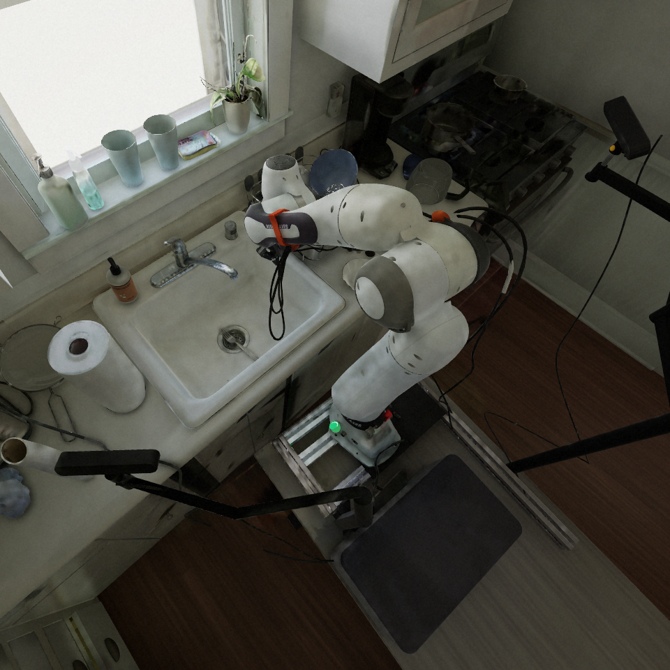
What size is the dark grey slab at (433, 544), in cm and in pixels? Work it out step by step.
Actual size ~ 41.4 cm
Edges: (365, 609), (491, 491)
Apparent size = sqrt((491 - 365)**2 + (609 - 491)**2) = 173 px
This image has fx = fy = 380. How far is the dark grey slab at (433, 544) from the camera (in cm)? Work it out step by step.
Depth = focal length * actual size / apparent size = 380 * 41.4 / 173 = 90.9 cm
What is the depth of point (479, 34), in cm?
166.8
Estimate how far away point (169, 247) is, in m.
1.322
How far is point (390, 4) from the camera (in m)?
0.879
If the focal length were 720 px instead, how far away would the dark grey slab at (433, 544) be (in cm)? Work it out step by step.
Depth = focal length * actual size / apparent size = 720 * 41.4 / 173 = 172.3 cm
